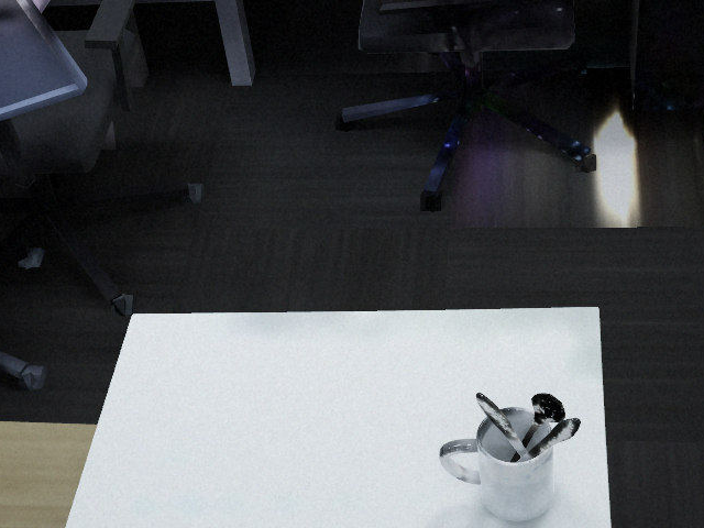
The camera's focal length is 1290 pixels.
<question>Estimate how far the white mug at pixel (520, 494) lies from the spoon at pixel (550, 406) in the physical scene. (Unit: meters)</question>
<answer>0.09 m</answer>
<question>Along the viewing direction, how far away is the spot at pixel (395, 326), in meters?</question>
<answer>1.44 m</answer>
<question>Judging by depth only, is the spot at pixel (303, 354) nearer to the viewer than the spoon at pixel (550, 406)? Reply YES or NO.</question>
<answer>NO</answer>
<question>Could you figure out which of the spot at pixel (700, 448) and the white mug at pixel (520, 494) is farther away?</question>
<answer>the spot at pixel (700, 448)</answer>
